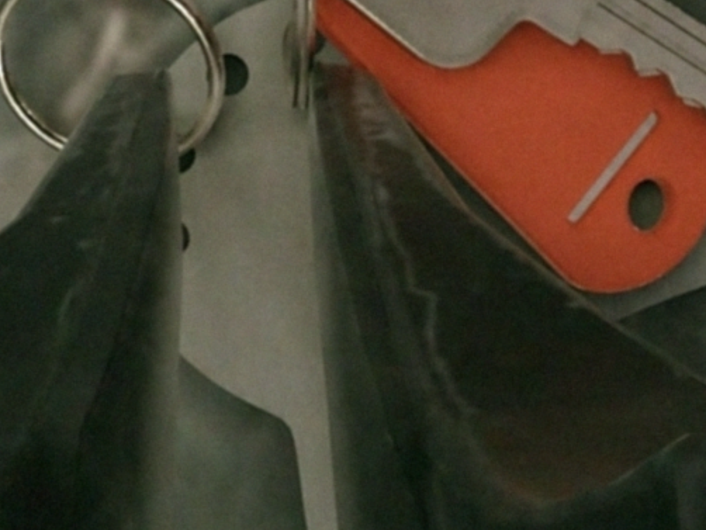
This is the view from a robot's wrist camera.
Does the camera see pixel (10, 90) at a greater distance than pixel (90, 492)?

Yep

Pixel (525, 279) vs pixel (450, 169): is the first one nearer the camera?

Yep

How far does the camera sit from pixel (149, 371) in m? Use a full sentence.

Pixel (149, 371) appears at a camera distance of 0.113 metres.

